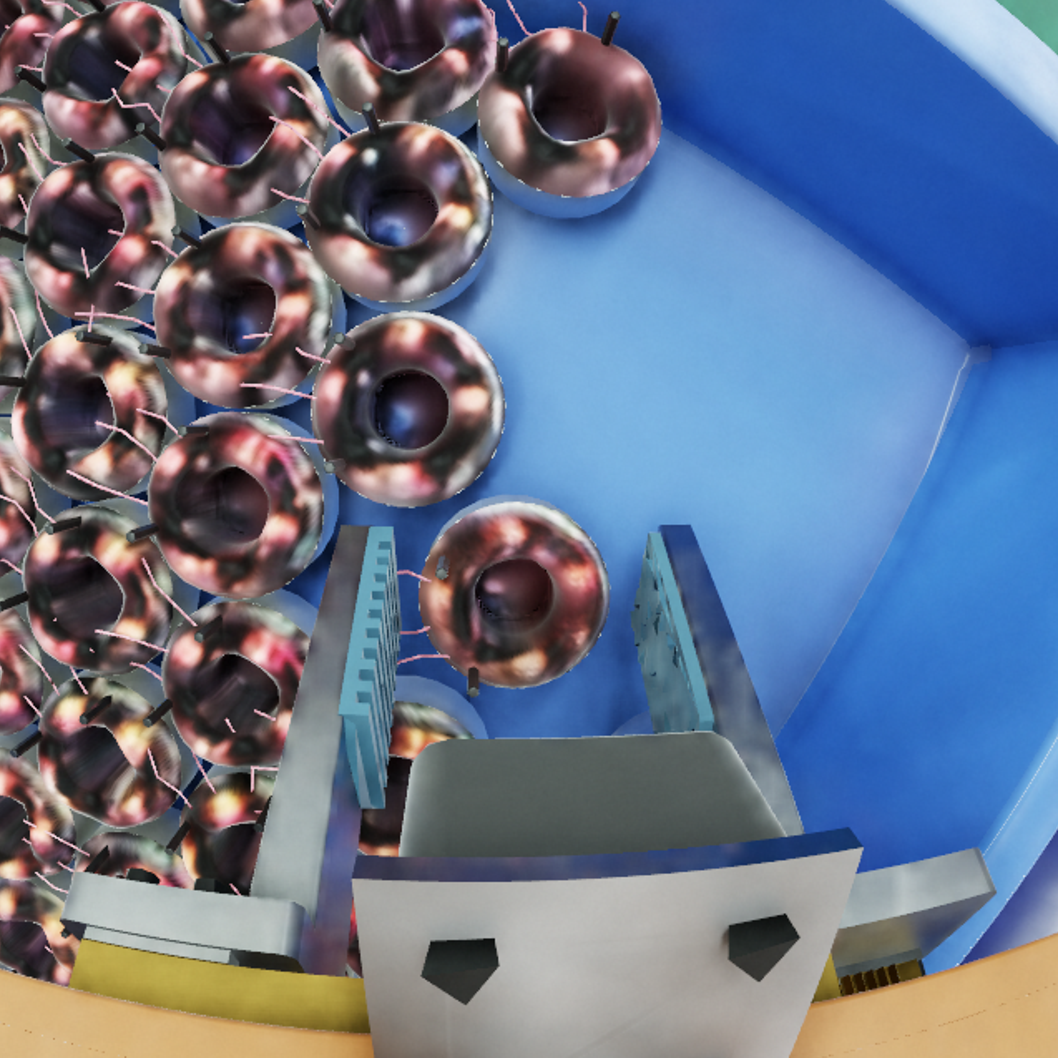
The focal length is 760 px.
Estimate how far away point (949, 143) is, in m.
0.10
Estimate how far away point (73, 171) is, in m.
0.13
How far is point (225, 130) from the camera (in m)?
0.14
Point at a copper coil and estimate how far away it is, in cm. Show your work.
Location: (517, 612)
Endpoints: (503, 495), (503, 687)
Span in the image = 687 − 495 = 192 px
Physical span ≈ 3.6 cm
Distance from the camera = focal length × physical span ÷ span in the image = 760 × 3.6 ÷ 192 = 14.2 cm
